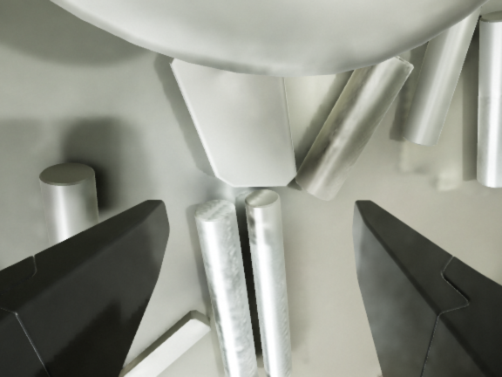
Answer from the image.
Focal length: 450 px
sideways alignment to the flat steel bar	Left: 11.5cm.
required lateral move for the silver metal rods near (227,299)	Left.
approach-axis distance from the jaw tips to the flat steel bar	15.0cm.
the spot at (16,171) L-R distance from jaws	Left: 18.3cm.
